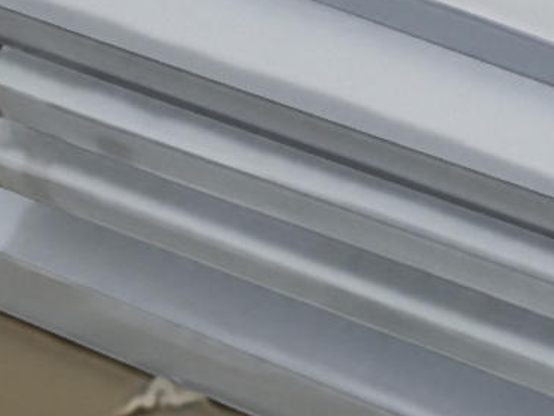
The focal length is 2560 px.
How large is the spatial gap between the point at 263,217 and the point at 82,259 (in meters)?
0.076

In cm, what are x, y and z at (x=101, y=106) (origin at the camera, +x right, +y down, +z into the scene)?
(-4.1, -2.4, 59.9)

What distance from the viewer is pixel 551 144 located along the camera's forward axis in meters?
0.541

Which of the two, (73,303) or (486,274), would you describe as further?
(73,303)

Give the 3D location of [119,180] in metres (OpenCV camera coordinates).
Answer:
(-0.038, -0.007, 0.623)

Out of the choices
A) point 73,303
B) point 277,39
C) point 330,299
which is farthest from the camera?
point 73,303

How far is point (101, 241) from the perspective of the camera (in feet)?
2.205

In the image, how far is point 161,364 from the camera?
0.683 metres

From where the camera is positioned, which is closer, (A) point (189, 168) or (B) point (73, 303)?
(A) point (189, 168)

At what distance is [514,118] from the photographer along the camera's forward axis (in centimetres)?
54.6

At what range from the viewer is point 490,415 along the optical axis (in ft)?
2.064

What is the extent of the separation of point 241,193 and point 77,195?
5.4 centimetres

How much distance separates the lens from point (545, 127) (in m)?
0.543

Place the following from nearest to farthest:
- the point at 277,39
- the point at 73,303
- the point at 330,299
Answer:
the point at 277,39
the point at 330,299
the point at 73,303

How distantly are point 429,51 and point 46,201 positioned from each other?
0.414 feet

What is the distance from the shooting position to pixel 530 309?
57.1cm

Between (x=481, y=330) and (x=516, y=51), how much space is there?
2.96 inches

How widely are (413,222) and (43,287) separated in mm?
145

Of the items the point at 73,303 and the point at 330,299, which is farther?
the point at 73,303

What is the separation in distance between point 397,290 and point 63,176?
0.090 metres

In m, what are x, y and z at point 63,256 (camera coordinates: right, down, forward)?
(-0.056, 0.013, 0.671)

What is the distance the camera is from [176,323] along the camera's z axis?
65.6 centimetres

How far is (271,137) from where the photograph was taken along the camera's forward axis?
0.572 metres
